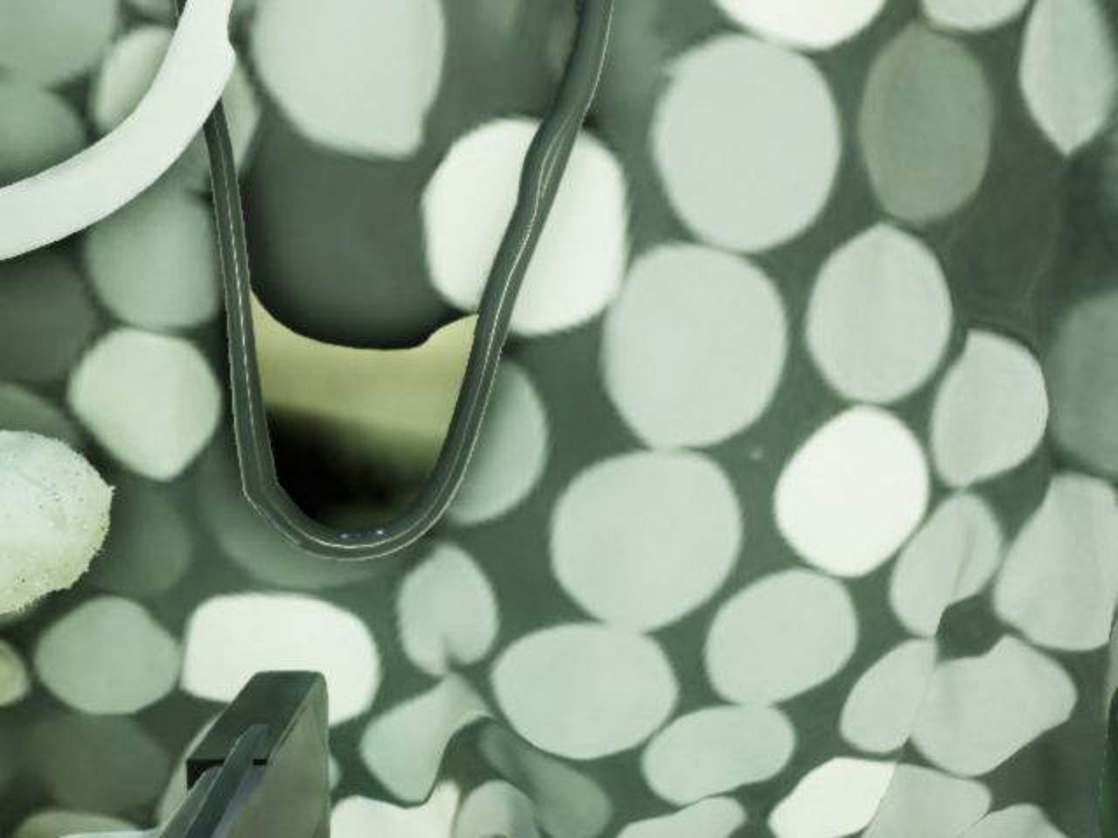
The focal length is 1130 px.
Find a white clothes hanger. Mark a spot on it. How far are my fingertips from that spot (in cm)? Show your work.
Where the fingertips would meet: pixel (700, 710), depth ≈ 13.0 cm
White clothes hanger: pixel (67, 198), depth ≈ 19.9 cm
Forward = object depth - fingertip depth = 19.9 - 13.0 = 6.9 cm
Right of the fingertips ≈ -10.3 cm
Down from the fingertips ≈ -7.3 cm
Total distance = √(forward² + right² + down²) = √(6.9² + (-10.3)² + (-7.3)²) = 14.4 cm
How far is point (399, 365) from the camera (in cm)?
22.7
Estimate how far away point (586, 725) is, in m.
0.269
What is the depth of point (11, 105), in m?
0.203
